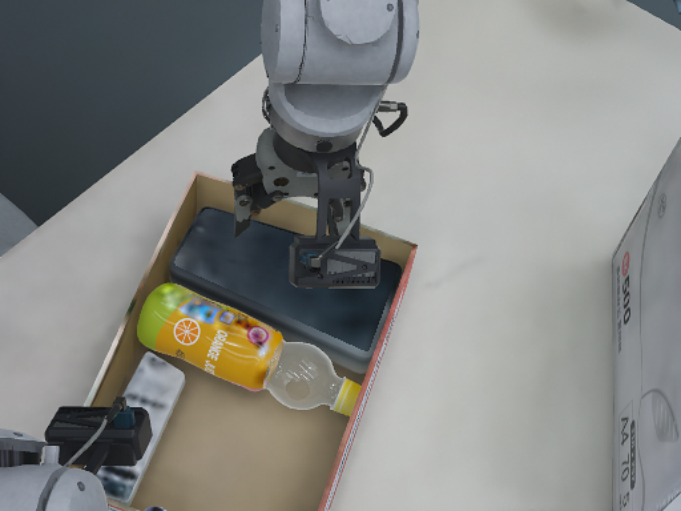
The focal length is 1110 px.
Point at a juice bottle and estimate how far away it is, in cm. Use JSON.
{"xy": [222, 338], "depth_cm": 100.0}
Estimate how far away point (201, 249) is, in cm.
106.7
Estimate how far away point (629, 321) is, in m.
1.069
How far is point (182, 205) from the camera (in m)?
1.068
